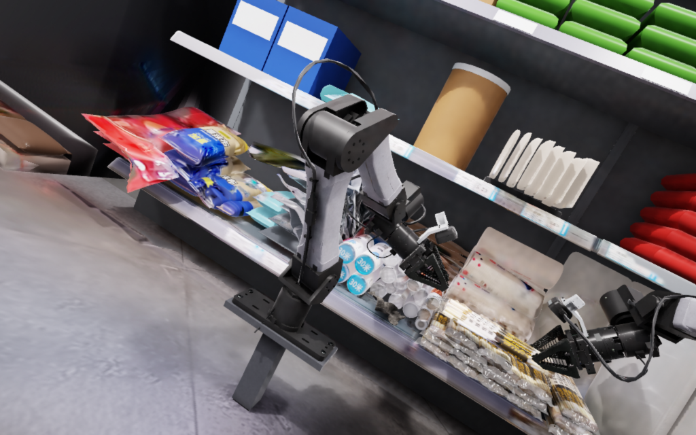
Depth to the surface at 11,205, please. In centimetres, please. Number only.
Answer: 101.8
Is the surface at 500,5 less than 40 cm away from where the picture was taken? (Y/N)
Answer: N.
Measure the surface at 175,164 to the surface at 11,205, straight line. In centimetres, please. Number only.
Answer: 40.6
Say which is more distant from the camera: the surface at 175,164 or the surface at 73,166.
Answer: surface at 73,166
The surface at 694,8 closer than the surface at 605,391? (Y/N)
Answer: N.
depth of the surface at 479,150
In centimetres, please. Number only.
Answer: 129.8
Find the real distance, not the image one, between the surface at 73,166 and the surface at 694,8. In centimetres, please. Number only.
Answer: 189.5
